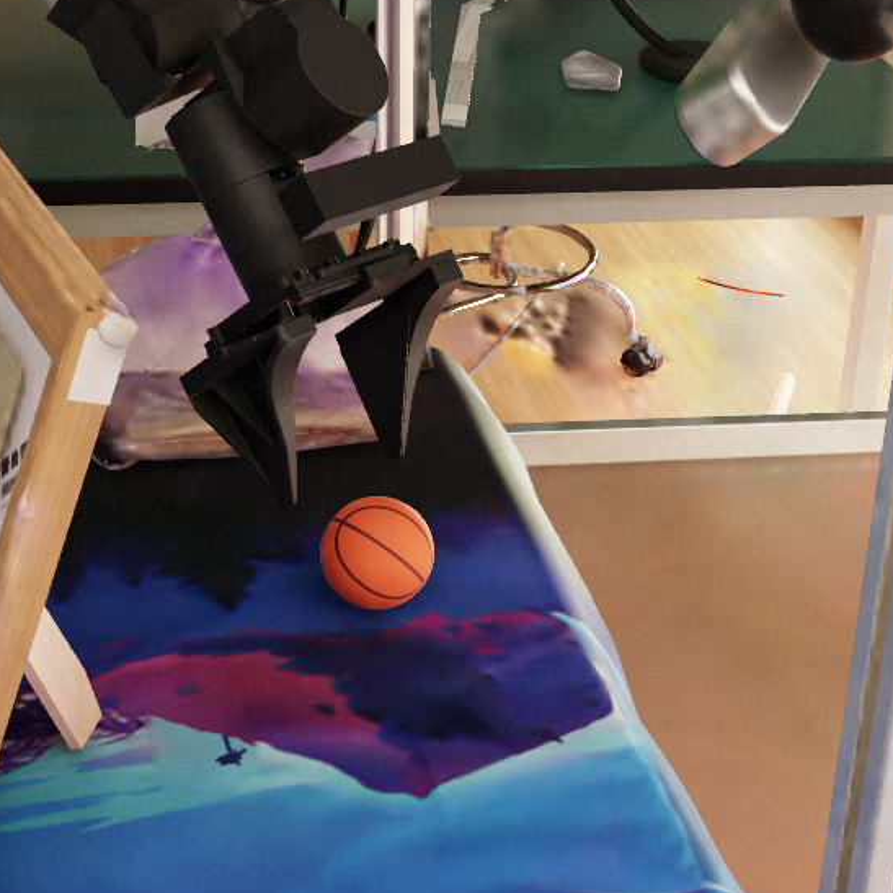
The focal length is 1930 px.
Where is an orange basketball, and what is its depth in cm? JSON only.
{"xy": [363, 562], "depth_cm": 101.5}
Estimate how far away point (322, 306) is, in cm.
101.1
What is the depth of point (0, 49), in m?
1.869
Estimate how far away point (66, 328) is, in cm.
61.0
